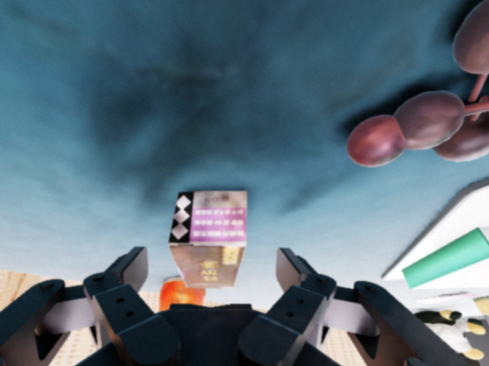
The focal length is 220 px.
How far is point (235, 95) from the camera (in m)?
0.087
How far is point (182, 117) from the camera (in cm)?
9.6
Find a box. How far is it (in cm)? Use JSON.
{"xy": [218, 227], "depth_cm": 12.8}
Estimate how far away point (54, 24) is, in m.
0.068
